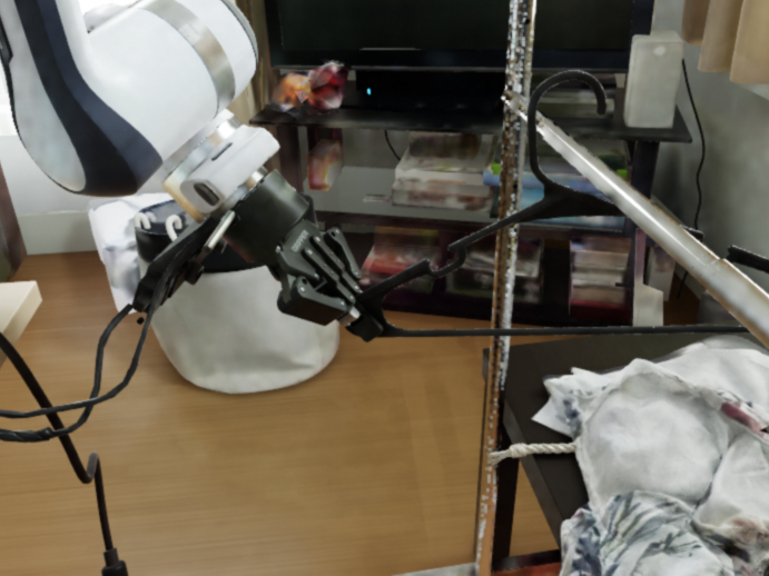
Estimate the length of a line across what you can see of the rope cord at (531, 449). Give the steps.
Real size ≈ 10.8 cm
Edge pixels: (488, 456), (576, 443)
Apparent size = √((576 − 488)² + (456 − 443)²) = 89 px
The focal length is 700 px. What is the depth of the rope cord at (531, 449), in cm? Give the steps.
Depth = focal length × real size / apparent size = 700 × 10.8 / 89 = 84.9 cm
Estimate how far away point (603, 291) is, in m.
1.83
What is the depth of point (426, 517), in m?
1.34
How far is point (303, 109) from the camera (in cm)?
187.2
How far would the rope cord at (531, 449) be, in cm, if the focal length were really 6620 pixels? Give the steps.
Depth = focal length × real size / apparent size = 6620 × 10.8 / 89 = 803.3 cm
